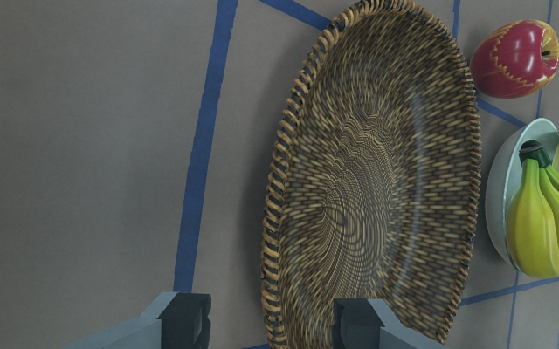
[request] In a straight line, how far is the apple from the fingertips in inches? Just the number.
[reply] 12.8
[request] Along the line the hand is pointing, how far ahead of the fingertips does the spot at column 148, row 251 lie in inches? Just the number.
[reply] 2.5
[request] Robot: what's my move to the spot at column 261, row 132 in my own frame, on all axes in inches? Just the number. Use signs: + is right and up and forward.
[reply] -0.4, 2.7, 3.8
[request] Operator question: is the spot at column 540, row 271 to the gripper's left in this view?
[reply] No
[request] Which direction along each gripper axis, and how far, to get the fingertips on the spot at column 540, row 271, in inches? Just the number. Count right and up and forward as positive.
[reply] 11.1, -2.7, 7.9
